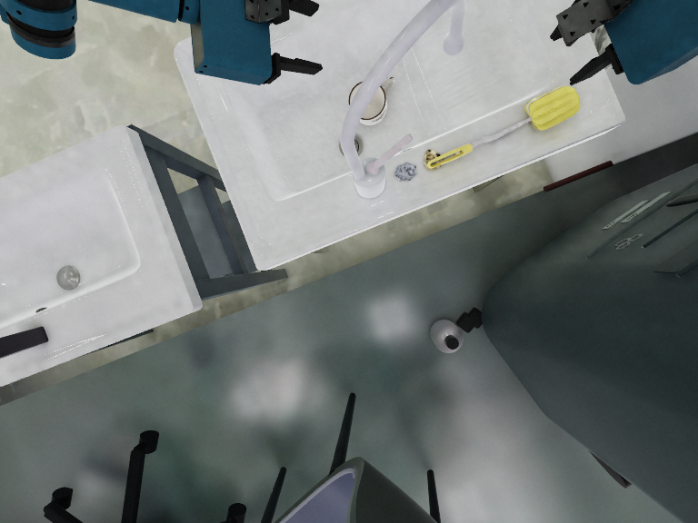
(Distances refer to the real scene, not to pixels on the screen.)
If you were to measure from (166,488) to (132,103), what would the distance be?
150.5 cm

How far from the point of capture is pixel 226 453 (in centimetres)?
121.9

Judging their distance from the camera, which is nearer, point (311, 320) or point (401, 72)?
point (401, 72)

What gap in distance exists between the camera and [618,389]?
0.523 m

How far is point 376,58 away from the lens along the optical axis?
0.823 m

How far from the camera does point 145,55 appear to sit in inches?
60.39

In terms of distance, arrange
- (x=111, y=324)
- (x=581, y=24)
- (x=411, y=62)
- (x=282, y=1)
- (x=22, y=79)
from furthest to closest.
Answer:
1. (x=22, y=79)
2. (x=411, y=62)
3. (x=111, y=324)
4. (x=282, y=1)
5. (x=581, y=24)

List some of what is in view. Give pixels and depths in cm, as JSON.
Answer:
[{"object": "white tap", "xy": [369, 190], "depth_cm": 60.4}, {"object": "yellow bottle brush", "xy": [565, 106], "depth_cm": 61.4}, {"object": "tap lever", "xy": [374, 167], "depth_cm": 56.0}, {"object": "small bottle", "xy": [439, 337], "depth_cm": 105.1}]

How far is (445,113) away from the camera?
0.776 m

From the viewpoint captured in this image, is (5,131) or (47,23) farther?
(5,131)

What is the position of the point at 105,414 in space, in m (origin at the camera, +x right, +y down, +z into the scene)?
(-0.837, 0.527, 1.253)

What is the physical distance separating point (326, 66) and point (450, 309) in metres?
0.770

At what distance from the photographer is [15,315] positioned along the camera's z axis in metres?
0.880

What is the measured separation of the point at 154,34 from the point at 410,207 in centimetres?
153.3

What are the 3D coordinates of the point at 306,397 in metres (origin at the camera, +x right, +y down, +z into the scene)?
(-0.138, 0.445, 1.193)

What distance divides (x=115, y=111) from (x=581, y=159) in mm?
1813

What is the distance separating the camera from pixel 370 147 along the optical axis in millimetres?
849

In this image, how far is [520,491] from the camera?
3.740 ft
